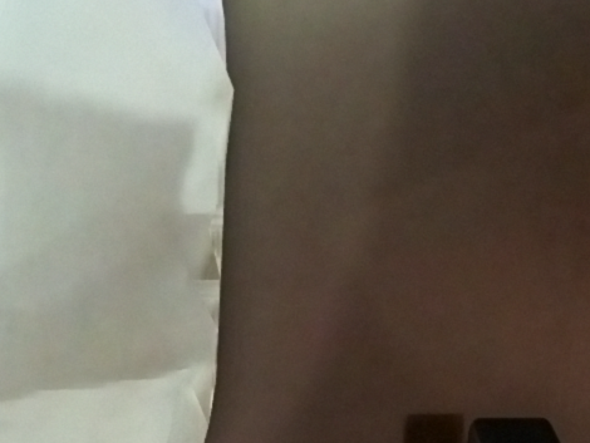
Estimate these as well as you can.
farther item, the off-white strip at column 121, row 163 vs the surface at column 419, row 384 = surface at column 419, row 384
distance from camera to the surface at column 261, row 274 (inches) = 6.3
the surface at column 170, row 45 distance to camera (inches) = 4.7
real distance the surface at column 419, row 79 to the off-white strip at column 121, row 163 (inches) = 1.7
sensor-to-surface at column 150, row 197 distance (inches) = 5.2
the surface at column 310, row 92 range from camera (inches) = 6.0
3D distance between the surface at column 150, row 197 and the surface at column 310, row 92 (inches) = 1.1
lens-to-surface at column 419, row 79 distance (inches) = 6.0
